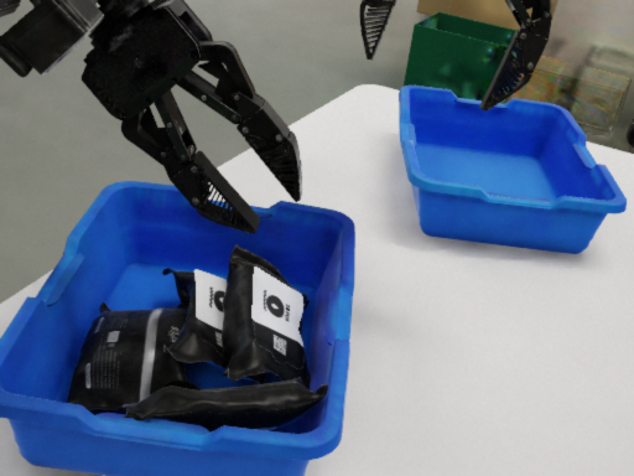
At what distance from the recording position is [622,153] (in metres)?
1.211

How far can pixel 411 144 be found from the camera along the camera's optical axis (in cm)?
93.5

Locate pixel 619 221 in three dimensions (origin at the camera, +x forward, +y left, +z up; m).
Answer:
(1.005, -0.379, 0.021)

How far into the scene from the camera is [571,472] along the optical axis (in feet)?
2.011

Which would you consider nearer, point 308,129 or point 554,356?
point 554,356

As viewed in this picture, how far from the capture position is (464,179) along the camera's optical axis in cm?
105.5

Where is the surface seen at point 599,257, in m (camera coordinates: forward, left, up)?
(0.917, -0.323, -0.022)

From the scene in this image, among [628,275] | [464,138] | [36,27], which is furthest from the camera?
[464,138]

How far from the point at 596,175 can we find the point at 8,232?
1.778 meters

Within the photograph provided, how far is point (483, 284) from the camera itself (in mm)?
836

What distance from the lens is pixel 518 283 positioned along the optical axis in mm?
846

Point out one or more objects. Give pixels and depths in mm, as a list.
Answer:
- black package (277, 308): 670 mm
- blue bin (538, 184): 1069 mm

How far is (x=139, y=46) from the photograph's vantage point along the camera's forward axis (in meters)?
0.534

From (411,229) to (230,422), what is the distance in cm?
44.4

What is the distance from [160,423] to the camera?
1.676ft

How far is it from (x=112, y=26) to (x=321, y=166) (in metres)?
0.531

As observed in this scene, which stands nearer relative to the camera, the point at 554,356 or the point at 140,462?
the point at 140,462

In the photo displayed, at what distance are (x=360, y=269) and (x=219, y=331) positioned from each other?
0.221 metres
